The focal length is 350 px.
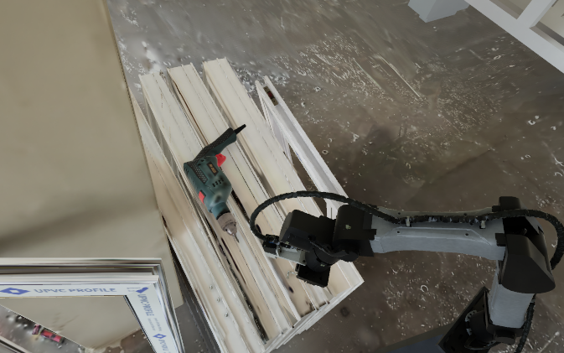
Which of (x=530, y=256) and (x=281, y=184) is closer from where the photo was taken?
(x=530, y=256)

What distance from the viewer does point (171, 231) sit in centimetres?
83.3

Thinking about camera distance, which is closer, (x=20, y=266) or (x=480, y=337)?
(x=20, y=266)

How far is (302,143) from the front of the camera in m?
0.821

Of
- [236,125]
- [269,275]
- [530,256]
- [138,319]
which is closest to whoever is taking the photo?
[530,256]

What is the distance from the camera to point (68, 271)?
481 millimetres

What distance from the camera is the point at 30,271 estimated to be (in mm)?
473

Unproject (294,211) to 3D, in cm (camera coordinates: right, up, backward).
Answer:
(2.2, -6.2, -61.4)

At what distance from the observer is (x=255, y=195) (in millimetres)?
918

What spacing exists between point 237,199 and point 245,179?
0.066 metres

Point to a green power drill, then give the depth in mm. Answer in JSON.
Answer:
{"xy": [202, 168], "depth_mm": 863}

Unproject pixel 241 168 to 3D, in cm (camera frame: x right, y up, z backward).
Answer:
(-11.2, 2.3, -96.3)

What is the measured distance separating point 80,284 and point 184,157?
1.721 feet

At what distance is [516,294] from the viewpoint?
0.577m

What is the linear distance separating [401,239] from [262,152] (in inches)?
21.98

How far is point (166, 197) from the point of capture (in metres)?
0.880

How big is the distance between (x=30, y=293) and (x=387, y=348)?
110.0cm

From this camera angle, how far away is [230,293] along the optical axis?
0.778 metres
